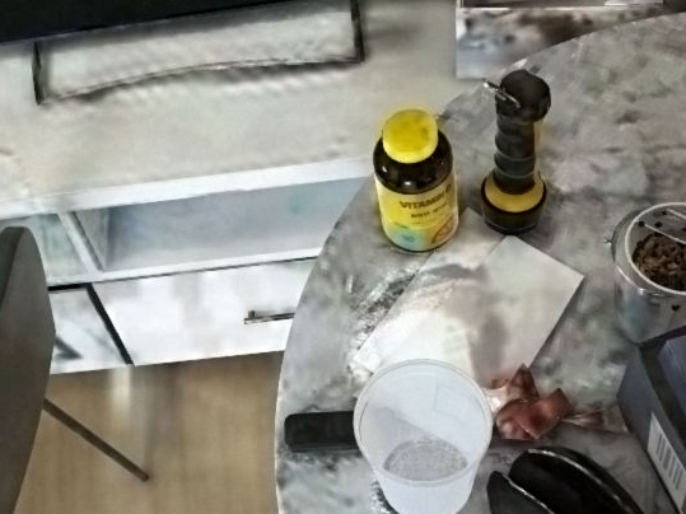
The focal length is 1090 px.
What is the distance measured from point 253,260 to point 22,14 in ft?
1.58

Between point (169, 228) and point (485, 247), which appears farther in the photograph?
point (169, 228)

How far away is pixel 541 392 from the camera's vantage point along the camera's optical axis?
3.562ft

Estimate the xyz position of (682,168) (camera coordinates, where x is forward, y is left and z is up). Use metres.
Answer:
(1.214, -0.366, 0.096)

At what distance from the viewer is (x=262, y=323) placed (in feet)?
5.83

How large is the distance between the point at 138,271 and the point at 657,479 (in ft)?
2.80

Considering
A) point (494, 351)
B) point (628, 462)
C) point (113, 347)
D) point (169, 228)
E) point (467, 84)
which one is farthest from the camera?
point (113, 347)

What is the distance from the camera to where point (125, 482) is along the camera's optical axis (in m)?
1.86

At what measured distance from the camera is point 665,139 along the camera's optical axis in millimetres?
1237

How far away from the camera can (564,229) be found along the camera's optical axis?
1.18m

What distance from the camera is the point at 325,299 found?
1161mm

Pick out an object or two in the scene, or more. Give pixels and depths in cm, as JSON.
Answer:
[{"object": "clear cup", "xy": [672, 258], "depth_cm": 102.7}, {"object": "translucent cup", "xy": [439, 435], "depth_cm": 106.0}, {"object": "black case", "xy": [583, 499], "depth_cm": 98.0}]

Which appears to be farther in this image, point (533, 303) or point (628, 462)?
point (533, 303)

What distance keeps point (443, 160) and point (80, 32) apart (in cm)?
69.4

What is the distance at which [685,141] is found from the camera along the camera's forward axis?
1232 mm

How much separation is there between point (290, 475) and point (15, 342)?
0.38m

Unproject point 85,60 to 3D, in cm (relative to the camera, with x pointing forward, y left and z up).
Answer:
(156.7, 37.4, 28.7)

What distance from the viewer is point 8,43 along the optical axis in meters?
1.54
